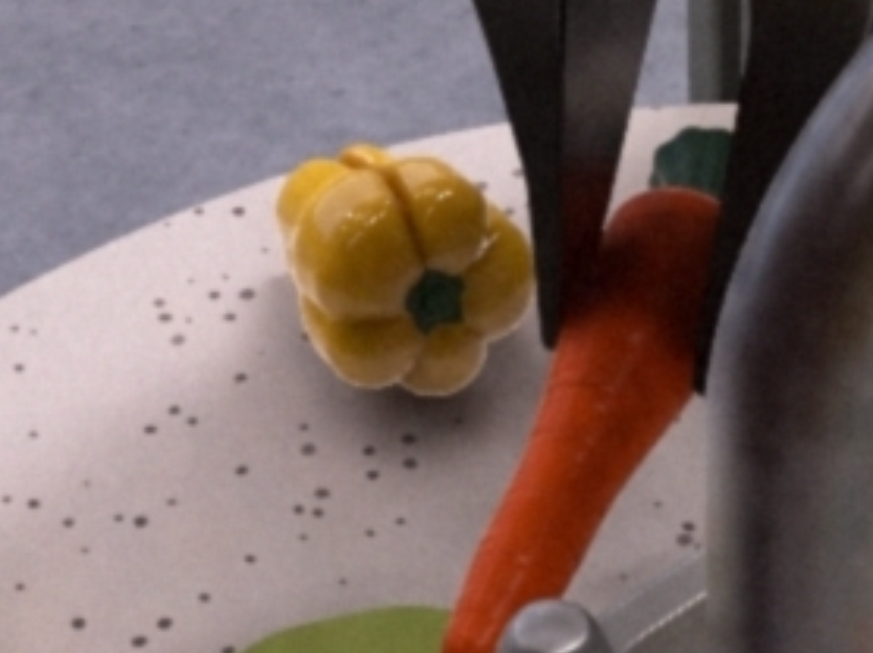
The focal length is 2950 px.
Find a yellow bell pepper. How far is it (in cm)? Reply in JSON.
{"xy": [384, 280], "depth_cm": 59.8}
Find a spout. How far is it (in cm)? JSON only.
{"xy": [770, 441], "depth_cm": 33.6}
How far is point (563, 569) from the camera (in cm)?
49.0
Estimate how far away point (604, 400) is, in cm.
50.8
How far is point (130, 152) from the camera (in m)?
1.610
